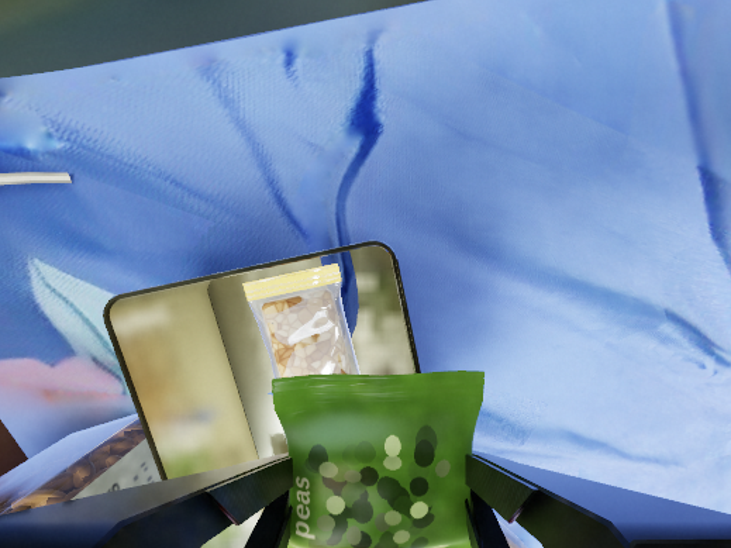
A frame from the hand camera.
From where the picture was taken, the snack packet seen at (299, 348) is about 20.3 centimeters away.
From the viewpoint of this photo, the white cord seen at (23, 176) is 21.1 centimeters away.
Of the two, the point at (417, 364) and the point at (130, 462), the one nearest the camera is the point at (417, 364).
The additional distance from the camera to the point at (278, 344), beyond the point at (95, 503), is 15.3 centimeters.
From the point at (278, 344) to the snack packet seen at (299, 348) it is 1.3 centimeters.
Looking through the camera, the point at (186, 299) is about 19.9 centimeters away.
